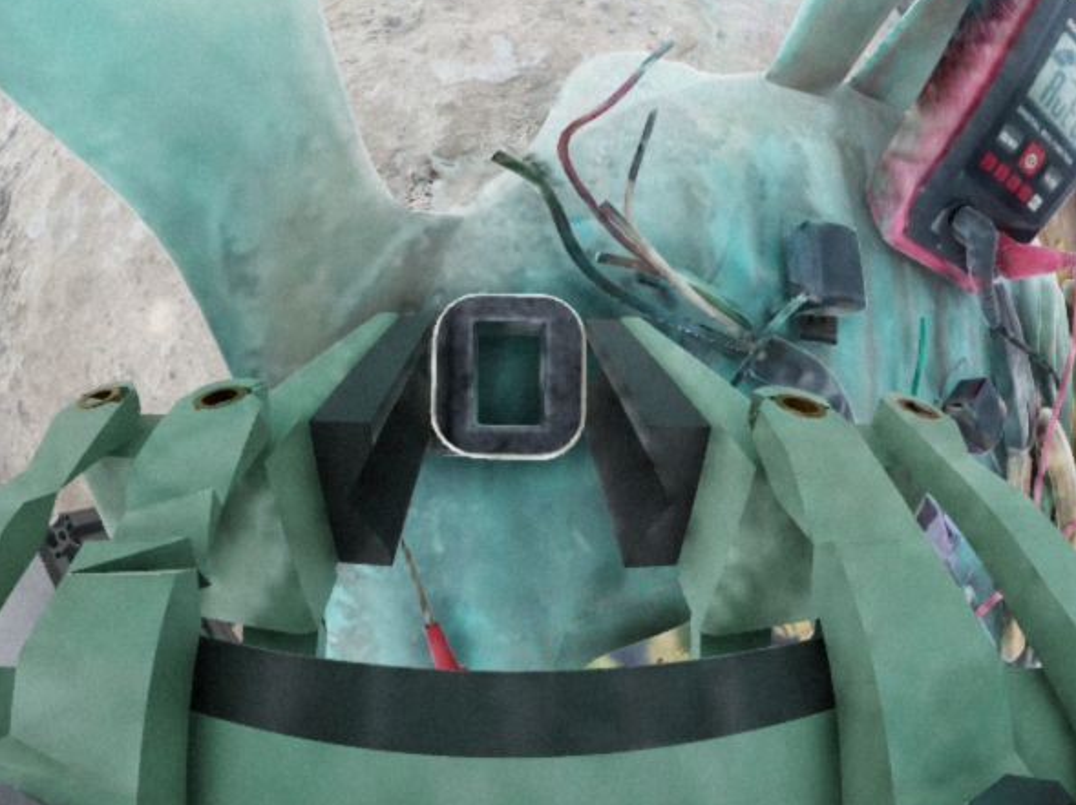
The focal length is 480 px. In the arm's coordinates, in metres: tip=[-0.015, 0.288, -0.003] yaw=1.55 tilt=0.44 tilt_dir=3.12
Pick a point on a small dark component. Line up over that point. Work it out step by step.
Small dark component: pixel (817, 250)
Where the gripper would land: (508, 373)
Gap right in the picture ≈ 0.081 m
Gap up in the picture ≈ 0.035 m
Picture right, in the arm's axes = (cos(yaw), sin(yaw)) = (cos(1.55), sin(1.55)) = (0.021, 1.000)
Picture up, in the arm's axes = (-sin(yaw), cos(yaw)) = (-1.000, 0.021)
Move = gap right × picture right + gap up × picture up = 0.081 × (0.021, 1.000) + 0.035 × (-1.000, 0.021) = (-0.033, 0.082) m
Goal = tip + move = (-0.015, 0.288) + (-0.033, 0.082) = (-0.048, 0.370) m
Distance to move = √((-0.033)² + 0.082²) = 0.088 m
Already lined up (within 0.02 m)? 0.088 ≥ 0.02, so no
